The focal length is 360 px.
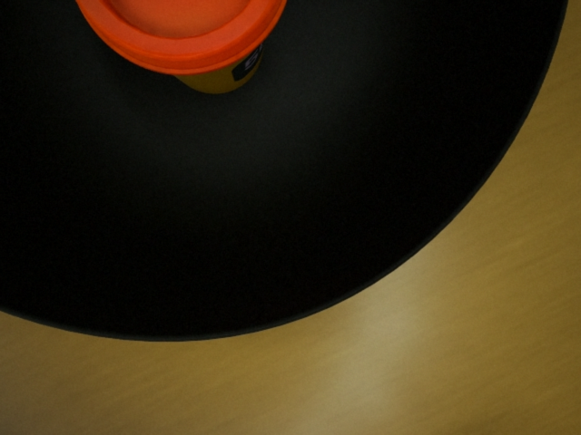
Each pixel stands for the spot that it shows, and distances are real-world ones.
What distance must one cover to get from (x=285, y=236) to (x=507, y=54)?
0.076 m

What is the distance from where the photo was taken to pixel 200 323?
0.081 meters

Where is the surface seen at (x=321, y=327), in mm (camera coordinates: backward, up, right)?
(-148, -46, 13)

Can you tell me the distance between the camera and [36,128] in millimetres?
117

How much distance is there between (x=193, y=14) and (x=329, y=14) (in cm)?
6.6

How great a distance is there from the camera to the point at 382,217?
9.8cm

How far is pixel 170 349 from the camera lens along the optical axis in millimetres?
145

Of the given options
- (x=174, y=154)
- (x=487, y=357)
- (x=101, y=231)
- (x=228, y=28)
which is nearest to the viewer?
(x=228, y=28)

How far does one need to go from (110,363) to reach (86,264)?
0.226 ft

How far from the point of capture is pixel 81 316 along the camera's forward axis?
0.078 metres

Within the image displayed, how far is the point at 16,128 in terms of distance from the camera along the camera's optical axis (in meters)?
0.113

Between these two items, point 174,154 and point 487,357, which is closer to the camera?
point 174,154

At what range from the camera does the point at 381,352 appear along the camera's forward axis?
15.0cm

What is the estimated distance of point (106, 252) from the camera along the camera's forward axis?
4.07 inches

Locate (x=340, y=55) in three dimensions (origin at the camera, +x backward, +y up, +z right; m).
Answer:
(-0.131, 0.059, 0.018)

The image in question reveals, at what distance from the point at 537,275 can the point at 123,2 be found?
175 millimetres

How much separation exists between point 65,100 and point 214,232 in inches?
2.72

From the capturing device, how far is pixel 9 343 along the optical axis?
142mm

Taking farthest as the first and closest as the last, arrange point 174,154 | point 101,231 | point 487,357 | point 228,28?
point 487,357, point 174,154, point 101,231, point 228,28

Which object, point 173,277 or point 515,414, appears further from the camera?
point 515,414

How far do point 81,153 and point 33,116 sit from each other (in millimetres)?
18

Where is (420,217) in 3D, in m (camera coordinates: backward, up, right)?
(-0.086, 0.000, 0.031)

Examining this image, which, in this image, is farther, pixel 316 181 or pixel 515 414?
pixel 515 414
